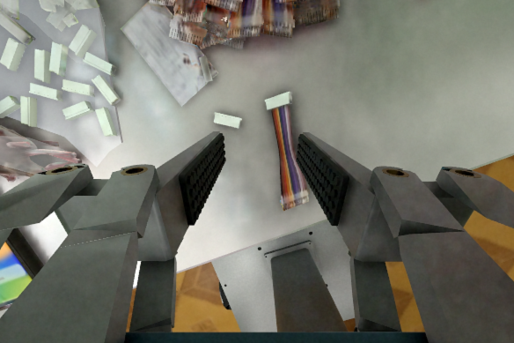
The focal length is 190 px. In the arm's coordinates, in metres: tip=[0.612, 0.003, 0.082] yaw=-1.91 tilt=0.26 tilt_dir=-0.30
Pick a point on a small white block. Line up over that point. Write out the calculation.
Small white block: at (34, 88)
Going straight down, the gripper lands at: (260, 148)
Error right in the picture ≈ -0.178 m
Error up in the picture ≈ 0.043 m
Picture right, in the arm's axes = (cos(yaw), sin(yaw)) = (cos(-1.91), sin(-1.91)) = (-0.333, -0.943)
Picture up, in the arm's axes = (-sin(yaw), cos(yaw)) = (0.943, -0.333)
Move = error right * picture right + error up * picture up = -0.178 * (-0.333, -0.943) + 0.043 * (0.943, -0.333) = (0.100, 0.154) m
Target = tip + move = (0.612, 0.003) + (0.100, 0.154) = (0.712, 0.157) m
Length of the move = sqrt(0.100^2 + 0.154^2) = 0.184 m
Lined up to begin with (within 0.02 m)? 0.184 >= 0.02, so no
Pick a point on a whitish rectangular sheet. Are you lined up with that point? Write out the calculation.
Whitish rectangular sheet: at (185, 76)
Going straight down, the gripper lands at: (260, 148)
Error right in the picture ≈ -0.060 m
Error up in the picture ≈ 0.054 m
Picture right, in the arm's axes = (cos(yaw), sin(yaw)) = (cos(-1.91), sin(-1.91)) = (-0.333, -0.943)
Picture up, in the arm's axes = (-sin(yaw), cos(yaw)) = (0.943, -0.333)
Move = error right * picture right + error up * picture up = -0.060 * (-0.333, -0.943) + 0.054 * (0.943, -0.333) = (0.071, 0.039) m
Target = tip + move = (0.612, 0.003) + (0.071, 0.039) = (0.683, 0.042) m
Length of the move = sqrt(0.071^2 + 0.039^2) = 0.081 m
Lined up (within 0.02 m)? 0.081 >= 0.02, so no
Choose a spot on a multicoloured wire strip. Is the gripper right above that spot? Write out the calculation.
Multicoloured wire strip: at (290, 166)
Going straight down, the gripper lands at: (260, 148)
Error right in the picture ≈ 0.025 m
Error up in the picture ≈ -0.014 m
Picture right, in the arm's axes = (cos(yaw), sin(yaw)) = (cos(-1.91), sin(-1.91)) = (-0.333, -0.943)
Picture up, in the arm's axes = (-sin(yaw), cos(yaw)) = (0.943, -0.333)
Move = error right * picture right + error up * picture up = 0.025 * (-0.333, -0.943) + (-0.014) * (0.943, -0.333) = (-0.022, -0.019) m
Target = tip + move = (0.612, 0.003) + (-0.022, -0.019) = (0.590, -0.016) m
Length of the move = sqrt((-0.022)^2 + (-0.019)^2) = 0.029 m
Lined up (within 0.02 m)? 0.029 >= 0.02, so no
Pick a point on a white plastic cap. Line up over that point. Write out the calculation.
White plastic cap: at (234, 123)
Going straight down, the gripper lands at: (260, 148)
Error right in the picture ≈ -0.022 m
Error up in the picture ≈ 0.019 m
Picture right, in the arm's axes = (cos(yaw), sin(yaw)) = (cos(-1.91), sin(-1.91)) = (-0.333, -0.943)
Picture up, in the arm's axes = (-sin(yaw), cos(yaw)) = (0.943, -0.333)
Move = error right * picture right + error up * picture up = -0.022 * (-0.333, -0.943) + 0.019 * (0.943, -0.333) = (0.025, 0.014) m
Target = tip + move = (0.612, 0.003) + (0.025, 0.014) = (0.637, 0.017) m
Length of the move = sqrt(0.025^2 + 0.014^2) = 0.029 m
Lined up to begin with (within 0.02 m)? 0.029 >= 0.02, so no
